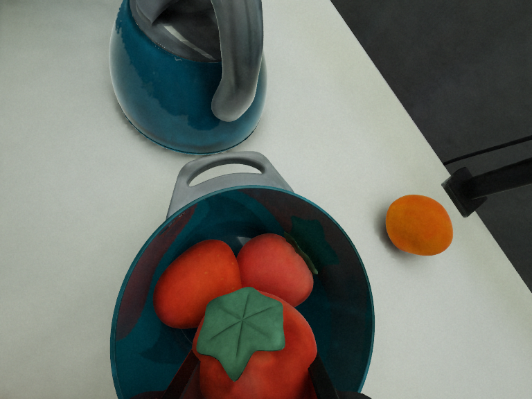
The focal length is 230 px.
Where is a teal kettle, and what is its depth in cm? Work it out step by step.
Pixel: (205, 95)
Opposite edges: (110, 77), (267, 77)
Size in pixels = 267 - 110 = 157 px
Real size ~ 10.9 cm
Distance from the camera = focal length * real size / size in pixels = 230 * 10.9 / 157 = 16.0 cm
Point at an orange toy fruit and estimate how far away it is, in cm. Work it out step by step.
Pixel: (404, 223)
Opposite edges: (419, 194), (419, 254)
Size in pixels = 254 - 194 = 60 px
Real size ~ 5.4 cm
Distance from the camera = focal length * real size / size in pixels = 230 * 5.4 / 60 = 20.7 cm
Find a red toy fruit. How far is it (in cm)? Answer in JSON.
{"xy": [235, 341], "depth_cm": 8.5}
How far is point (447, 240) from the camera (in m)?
0.190
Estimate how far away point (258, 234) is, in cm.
18.7
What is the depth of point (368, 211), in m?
0.227
